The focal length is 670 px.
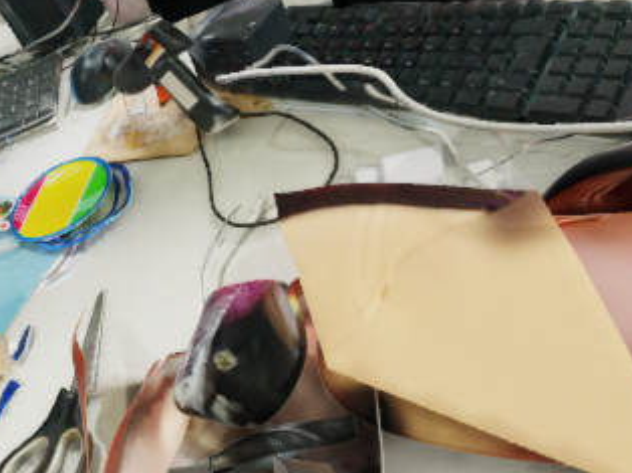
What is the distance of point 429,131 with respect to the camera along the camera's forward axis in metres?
0.534

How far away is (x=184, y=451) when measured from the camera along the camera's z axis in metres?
0.399

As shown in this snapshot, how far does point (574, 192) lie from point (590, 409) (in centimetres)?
16.0

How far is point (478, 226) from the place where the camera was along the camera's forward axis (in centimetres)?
34.6

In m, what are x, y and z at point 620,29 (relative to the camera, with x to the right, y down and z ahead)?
(0.203, -0.139, 0.516)

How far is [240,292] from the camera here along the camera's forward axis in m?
0.388

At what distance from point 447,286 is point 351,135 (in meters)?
0.251

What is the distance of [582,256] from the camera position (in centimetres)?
38.2

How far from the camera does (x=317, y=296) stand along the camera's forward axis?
36.9 centimetres

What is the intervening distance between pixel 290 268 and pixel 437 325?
0.171 meters

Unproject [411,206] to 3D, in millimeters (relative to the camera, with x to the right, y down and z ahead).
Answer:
(46, -14, 361)

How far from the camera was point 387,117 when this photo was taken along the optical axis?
0.556 m

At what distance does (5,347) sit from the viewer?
1.692 ft
